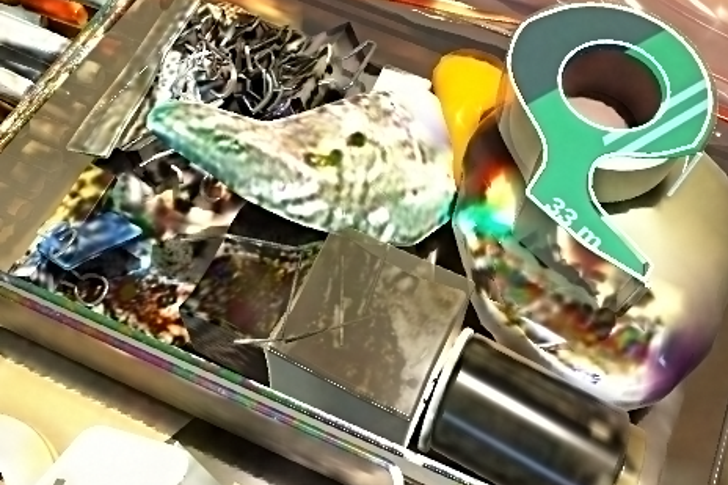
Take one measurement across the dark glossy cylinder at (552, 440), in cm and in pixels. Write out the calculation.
Real size ≈ 5.9 cm
Edges: (436, 385), (638, 482)
Size in the image = √((638 − 436)² + (482 − 385)²) = 224 px
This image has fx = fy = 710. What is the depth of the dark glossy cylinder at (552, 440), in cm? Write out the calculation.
Depth = focal length × real size / size in the image = 710 × 5.9 / 224 = 18.7 cm
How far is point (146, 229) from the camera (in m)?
0.249
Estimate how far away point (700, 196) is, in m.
0.226
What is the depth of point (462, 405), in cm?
19.3
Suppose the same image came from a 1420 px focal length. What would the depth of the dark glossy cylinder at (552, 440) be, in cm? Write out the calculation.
Depth = focal length × real size / size in the image = 1420 × 5.9 / 224 = 37.4 cm
